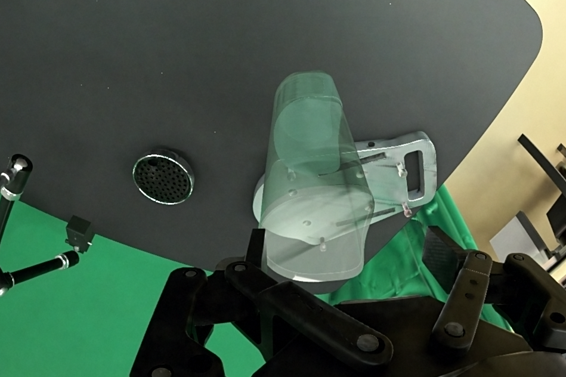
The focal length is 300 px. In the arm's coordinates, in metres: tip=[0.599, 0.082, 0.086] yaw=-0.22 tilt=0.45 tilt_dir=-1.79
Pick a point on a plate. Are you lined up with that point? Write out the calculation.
Plate: at (390, 167)
Going straight down, the gripper lands at: (339, 209)
Error right in the picture ≈ 0.113 m
Error up in the picture ≈ -0.114 m, ignoring height (the point only appears above the landing spot because of the viewpoint)
Picture right, in the arm's axes = (cos(yaw), sin(yaw)) = (cos(-0.22), sin(-0.22)) = (0.976, -0.218)
Picture up, in the arm's axes = (-sin(yaw), cos(yaw)) = (0.218, 0.976)
Move = error right × picture right + error up × picture up = 0.113 × (0.976, -0.218) + (-0.114) × (0.218, 0.976) = (0.085, -0.136) m
Target = tip + move = (0.599, 0.082) + (0.085, -0.136) = (0.684, -0.054) m
Length of the move = √(0.085² + (-0.136)²) = 0.160 m
Lined up (within 0.02 m)? 0.160 ≥ 0.02, so no
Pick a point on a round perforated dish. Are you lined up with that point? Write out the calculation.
Round perforated dish: at (181, 160)
Going straight down, the gripper lands at: (339, 209)
Error right in the picture ≈ -0.172 m
Error up in the picture ≈ -0.098 m, ignoring height (the point only appears above the landing spot because of the viewpoint)
Picture right, in the arm's axes = (cos(yaw), sin(yaw)) = (cos(-0.22), sin(-0.22)) = (0.976, -0.218)
Picture up, in the arm's axes = (-sin(yaw), cos(yaw)) = (0.218, 0.976)
Move = error right × picture right + error up × picture up = -0.172 × (0.976, -0.218) + (-0.098) × (0.218, 0.976) = (-0.189, -0.058) m
Target = tip + move = (0.599, 0.082) + (-0.189, -0.058) = (0.410, 0.024) m
Length of the move = √((-0.189)² + (-0.058)²) = 0.198 m
Lined up (within 0.02 m)? 0.198 ≥ 0.02, so no
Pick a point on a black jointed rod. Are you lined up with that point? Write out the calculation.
Black jointed rod: at (13, 176)
Going straight down, the gripper lands at: (339, 209)
Error right in the picture ≈ -0.331 m
Error up in the picture ≈ -0.022 m, ignoring height (the point only appears above the landing spot because of the viewpoint)
Picture right, in the arm's axes = (cos(yaw), sin(yaw)) = (cos(-0.22), sin(-0.22)) = (0.976, -0.218)
Picture up, in the arm's axes = (-sin(yaw), cos(yaw)) = (0.218, 0.976)
Move = error right × picture right + error up × picture up = -0.331 × (0.976, -0.218) + (-0.022) × (0.218, 0.976) = (-0.328, 0.051) m
Target = tip + move = (0.599, 0.082) + (-0.328, 0.051) = (0.271, 0.133) m
Length of the move = √((-0.328)² + 0.051²) = 0.332 m
Lined up (within 0.02 m)? 0.332 ≥ 0.02, so no
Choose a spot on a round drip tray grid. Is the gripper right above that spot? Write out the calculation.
Round drip tray grid: at (153, 168)
Going straight down, the gripper lands at: (339, 209)
Error right in the picture ≈ -0.213 m
Error up in the picture ≈ -0.107 m, ignoring height (the point only appears above the landing spot because of the viewpoint)
Picture right, in the arm's axes = (cos(yaw), sin(yaw)) = (cos(-0.22), sin(-0.22)) = (0.976, -0.218)
Picture up, in the arm's axes = (-sin(yaw), cos(yaw)) = (0.218, 0.976)
Move = error right × picture right + error up × picture up = -0.213 × (0.976, -0.218) + (-0.107) × (0.218, 0.976) = (-0.231, -0.058) m
Target = tip + move = (0.599, 0.082) + (-0.231, -0.058) = (0.368, 0.024) m
Length of the move = √((-0.231)² + (-0.058)²) = 0.238 m
Lined up (within 0.02 m)? 0.238 ≥ 0.02, so no
